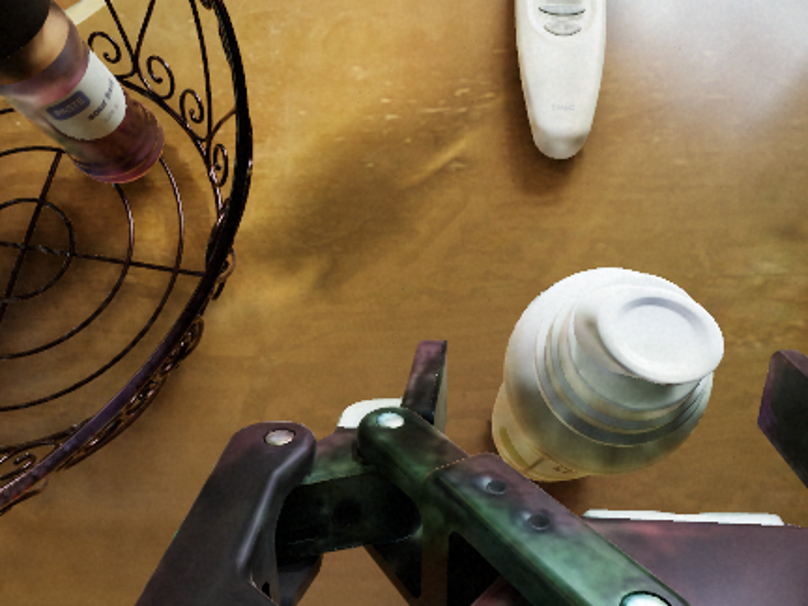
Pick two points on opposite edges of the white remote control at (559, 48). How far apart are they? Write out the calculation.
Actual size: about 4.6 cm
Endpoints: (518, 48), (604, 48)
Apparent size = 604 - 518 = 86 px
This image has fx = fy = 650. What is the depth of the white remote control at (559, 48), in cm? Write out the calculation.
Distance from the camera = focal length * actual size / apparent size = 650 * 4.6 / 86 = 34.8 cm
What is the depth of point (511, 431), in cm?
23.2
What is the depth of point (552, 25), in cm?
35.0
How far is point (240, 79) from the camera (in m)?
0.239
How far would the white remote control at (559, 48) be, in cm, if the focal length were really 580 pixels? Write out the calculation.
Distance from the camera = focal length * actual size / apparent size = 580 * 4.6 / 86 = 31.0 cm
